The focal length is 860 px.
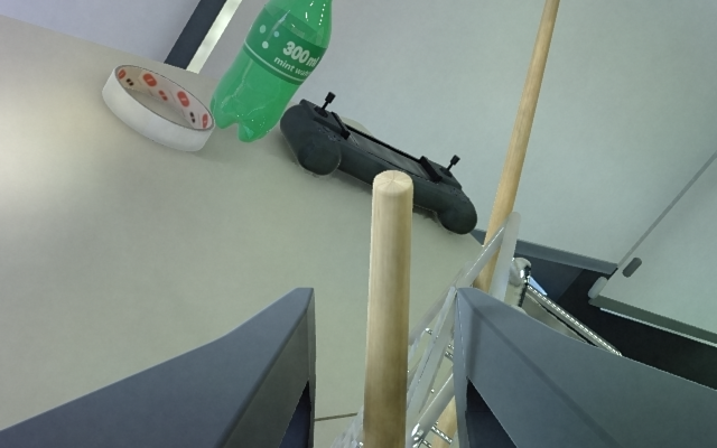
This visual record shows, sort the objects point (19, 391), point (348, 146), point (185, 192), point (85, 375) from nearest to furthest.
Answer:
point (19, 391) → point (85, 375) → point (185, 192) → point (348, 146)

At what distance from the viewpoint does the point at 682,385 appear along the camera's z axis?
0.070m

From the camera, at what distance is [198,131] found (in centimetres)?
63.0

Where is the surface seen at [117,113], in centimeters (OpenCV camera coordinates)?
(-17.1, -7.8, 61.4)

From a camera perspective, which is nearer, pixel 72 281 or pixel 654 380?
pixel 654 380

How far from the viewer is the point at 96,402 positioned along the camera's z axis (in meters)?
0.065

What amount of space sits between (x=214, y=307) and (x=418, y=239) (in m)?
0.328

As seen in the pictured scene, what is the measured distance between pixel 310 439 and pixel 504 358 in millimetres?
36

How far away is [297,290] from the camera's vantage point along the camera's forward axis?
0.383 ft

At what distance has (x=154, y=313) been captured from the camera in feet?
1.461

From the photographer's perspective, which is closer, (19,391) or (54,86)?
(19,391)

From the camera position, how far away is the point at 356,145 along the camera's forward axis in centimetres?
79.0

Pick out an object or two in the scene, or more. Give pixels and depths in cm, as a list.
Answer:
- wooden chopstick (384, 286): 9.4 cm
- green bottle (273, 47): 67.4 cm
- black remote controller (322, 152): 73.5 cm

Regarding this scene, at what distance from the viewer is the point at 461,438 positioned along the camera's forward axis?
0.382 feet

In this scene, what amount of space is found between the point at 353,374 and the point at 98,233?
0.168m

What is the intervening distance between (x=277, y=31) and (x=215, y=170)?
0.400 feet

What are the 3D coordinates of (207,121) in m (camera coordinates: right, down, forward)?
(-0.117, -0.079, 0.669)

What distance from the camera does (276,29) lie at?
67.1cm
